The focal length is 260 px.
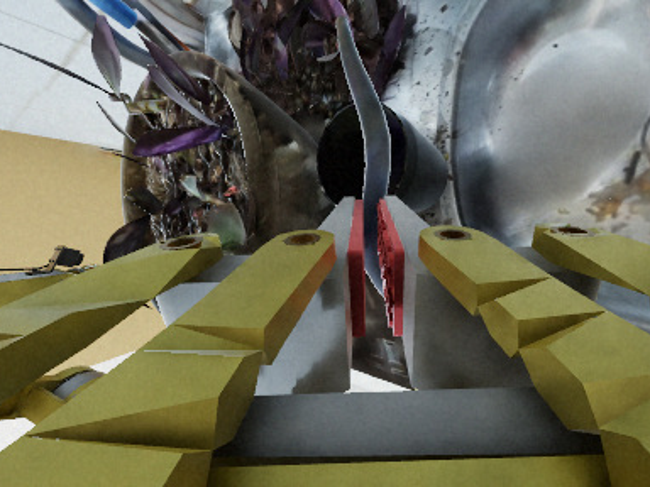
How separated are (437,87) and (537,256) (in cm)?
27.7

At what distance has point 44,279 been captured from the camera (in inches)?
14.43

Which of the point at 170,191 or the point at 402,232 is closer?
the point at 402,232

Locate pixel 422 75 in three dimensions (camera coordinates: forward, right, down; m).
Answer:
(0.260, 0.104, -0.174)

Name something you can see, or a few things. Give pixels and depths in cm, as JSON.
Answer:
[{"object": "purple plants", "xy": [158, 144], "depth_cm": 21.8}]

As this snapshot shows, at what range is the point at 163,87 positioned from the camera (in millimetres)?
191

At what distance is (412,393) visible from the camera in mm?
20

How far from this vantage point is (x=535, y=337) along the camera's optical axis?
2.0 cm

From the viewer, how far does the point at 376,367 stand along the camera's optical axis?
0.310 meters

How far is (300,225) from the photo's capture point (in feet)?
0.797

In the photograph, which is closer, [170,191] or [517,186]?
[517,186]

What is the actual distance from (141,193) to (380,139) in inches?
9.22

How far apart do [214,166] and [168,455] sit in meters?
0.285

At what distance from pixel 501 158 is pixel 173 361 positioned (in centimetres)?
38.0

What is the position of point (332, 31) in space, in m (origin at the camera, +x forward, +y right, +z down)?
(0.263, 0.012, -0.209)

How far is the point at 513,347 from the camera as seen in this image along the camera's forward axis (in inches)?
0.80

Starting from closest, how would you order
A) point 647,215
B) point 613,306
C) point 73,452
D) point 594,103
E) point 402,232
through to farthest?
point 73,452 → point 402,232 → point 613,306 → point 647,215 → point 594,103

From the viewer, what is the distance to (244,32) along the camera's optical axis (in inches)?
14.89
